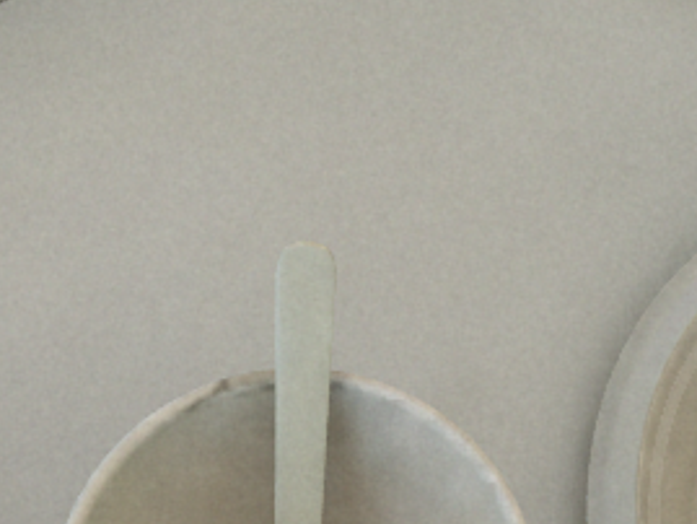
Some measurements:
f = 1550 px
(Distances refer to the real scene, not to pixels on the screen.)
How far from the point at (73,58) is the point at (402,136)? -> roughly 10.5 centimeters
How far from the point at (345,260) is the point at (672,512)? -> roughly 11.5 centimeters
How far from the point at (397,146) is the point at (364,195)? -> roughly 2.1 centimeters
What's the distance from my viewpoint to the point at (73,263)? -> roughly 44.3 centimeters
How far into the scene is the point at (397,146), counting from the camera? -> roughly 46.9 centimeters
